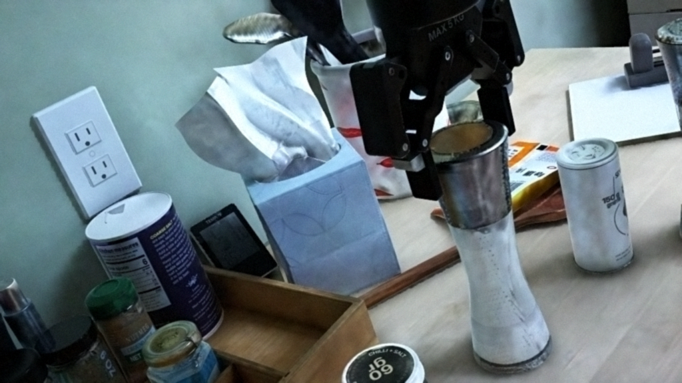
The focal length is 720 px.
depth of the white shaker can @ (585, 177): 23.0 in.
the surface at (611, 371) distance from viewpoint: 20.8 in.
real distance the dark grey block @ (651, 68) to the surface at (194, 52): 22.1 in.
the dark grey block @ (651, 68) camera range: 35.6 in.
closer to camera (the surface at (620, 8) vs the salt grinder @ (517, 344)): The salt grinder @ (517, 344).
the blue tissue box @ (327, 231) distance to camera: 26.8 in.
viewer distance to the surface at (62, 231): 27.5 in.
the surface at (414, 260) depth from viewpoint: 29.0 in.
